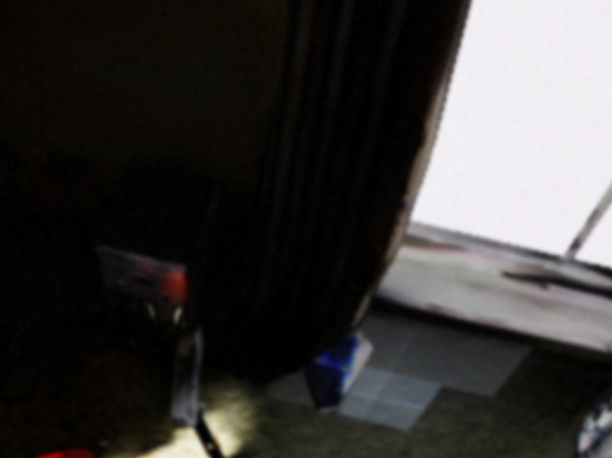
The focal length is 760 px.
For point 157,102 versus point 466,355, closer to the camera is point 157,102.
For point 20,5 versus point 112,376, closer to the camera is point 20,5.
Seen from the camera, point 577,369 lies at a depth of 1.69 m.
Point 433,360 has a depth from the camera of 1.66 m.
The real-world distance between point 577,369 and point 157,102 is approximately 1.12 m.
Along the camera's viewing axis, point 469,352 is 1.68 m out.
